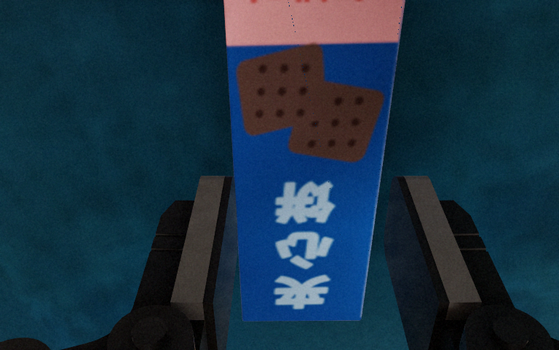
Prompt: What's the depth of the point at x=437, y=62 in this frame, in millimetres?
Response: 221 millimetres

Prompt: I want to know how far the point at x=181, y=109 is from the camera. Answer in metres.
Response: 0.233 metres

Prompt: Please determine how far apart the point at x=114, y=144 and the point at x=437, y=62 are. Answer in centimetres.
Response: 14.1 centimetres

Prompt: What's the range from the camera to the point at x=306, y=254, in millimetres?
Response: 211 millimetres

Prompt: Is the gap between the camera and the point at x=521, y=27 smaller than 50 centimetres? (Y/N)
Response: Y

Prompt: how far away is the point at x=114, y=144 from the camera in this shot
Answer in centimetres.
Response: 24.3 centimetres

